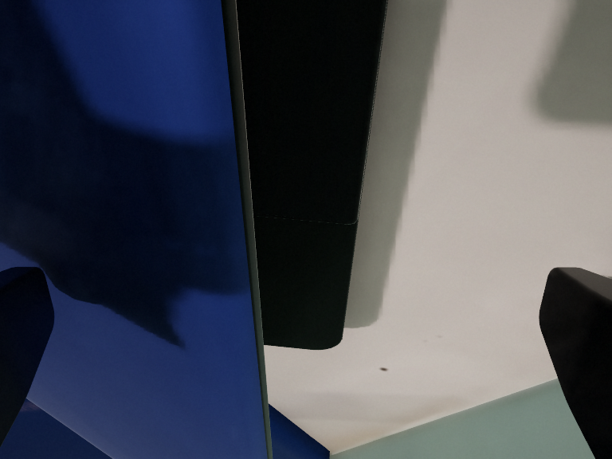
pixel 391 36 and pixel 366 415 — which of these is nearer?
pixel 391 36

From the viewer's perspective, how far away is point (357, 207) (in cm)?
18.1

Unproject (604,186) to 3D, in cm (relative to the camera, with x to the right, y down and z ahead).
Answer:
(8.8, -1.3, 18.6)

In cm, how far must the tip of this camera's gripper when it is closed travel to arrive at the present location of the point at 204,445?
5.1

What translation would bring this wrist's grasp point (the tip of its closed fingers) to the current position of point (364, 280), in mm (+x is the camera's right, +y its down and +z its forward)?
(24, 10, 144)

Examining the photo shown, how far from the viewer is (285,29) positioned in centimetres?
13.6

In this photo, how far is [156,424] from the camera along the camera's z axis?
5.34 inches

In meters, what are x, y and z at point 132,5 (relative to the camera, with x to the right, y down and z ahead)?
(-0.012, -0.016, 0.044)

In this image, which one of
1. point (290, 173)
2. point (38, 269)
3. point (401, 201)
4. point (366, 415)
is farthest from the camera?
point (366, 415)

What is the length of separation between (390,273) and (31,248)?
159mm

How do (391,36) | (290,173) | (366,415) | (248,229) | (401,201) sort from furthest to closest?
(366,415) > (401,201) > (290,173) > (391,36) > (248,229)

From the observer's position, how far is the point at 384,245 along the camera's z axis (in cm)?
22.1

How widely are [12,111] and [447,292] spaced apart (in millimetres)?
199

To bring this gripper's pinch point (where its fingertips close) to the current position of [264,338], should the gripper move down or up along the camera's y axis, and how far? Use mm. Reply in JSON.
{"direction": "down", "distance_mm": 35}

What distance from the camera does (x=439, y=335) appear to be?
0.879ft

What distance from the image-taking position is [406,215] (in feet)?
0.677

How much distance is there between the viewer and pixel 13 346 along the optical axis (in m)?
0.083

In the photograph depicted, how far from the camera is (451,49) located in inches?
6.06

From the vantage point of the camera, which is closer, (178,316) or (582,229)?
(178,316)

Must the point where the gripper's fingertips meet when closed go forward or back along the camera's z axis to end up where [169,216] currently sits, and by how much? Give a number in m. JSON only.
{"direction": "back", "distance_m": 0.031}

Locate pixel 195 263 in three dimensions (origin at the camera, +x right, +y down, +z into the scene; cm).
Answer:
(-1.2, 0.4, 7.0)

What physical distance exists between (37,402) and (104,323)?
0.466 ft

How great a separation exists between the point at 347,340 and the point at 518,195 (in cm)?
11.5

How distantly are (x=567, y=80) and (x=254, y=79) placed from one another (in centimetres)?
7.8

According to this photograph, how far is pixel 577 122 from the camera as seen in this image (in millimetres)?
168

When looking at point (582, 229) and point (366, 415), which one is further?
point (366, 415)
